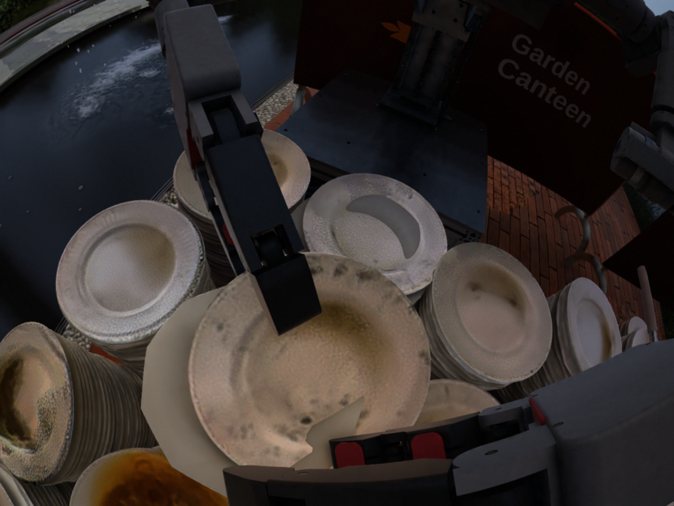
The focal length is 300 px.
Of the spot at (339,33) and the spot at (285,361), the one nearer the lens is the spot at (285,361).
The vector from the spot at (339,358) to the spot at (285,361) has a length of 5 centimetres.
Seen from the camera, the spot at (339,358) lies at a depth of 28 centimetres.
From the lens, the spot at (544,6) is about 26 centimetres away.
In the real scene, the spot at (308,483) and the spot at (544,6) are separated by 61 centimetres, point to point.
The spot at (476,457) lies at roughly 9 centimetres from the camera.
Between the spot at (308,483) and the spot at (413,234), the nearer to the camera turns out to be the spot at (308,483).
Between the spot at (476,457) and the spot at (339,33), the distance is 118 centimetres.
